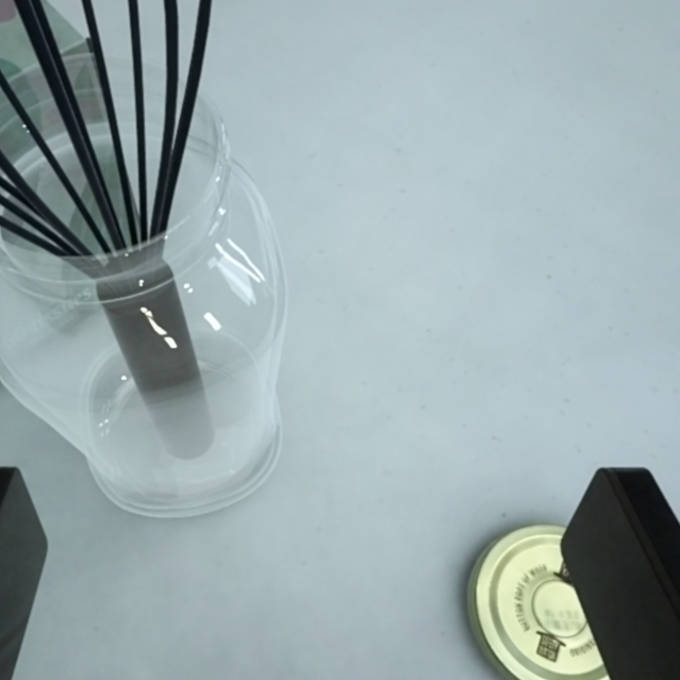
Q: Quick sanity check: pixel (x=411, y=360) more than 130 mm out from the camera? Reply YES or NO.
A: YES
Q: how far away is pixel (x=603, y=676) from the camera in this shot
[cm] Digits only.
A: 24.1
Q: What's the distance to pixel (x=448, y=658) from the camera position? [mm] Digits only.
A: 248
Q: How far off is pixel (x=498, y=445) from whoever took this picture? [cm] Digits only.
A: 29.3
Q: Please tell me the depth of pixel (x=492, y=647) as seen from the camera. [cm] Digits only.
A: 24.1
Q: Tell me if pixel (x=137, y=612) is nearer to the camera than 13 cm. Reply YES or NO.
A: NO
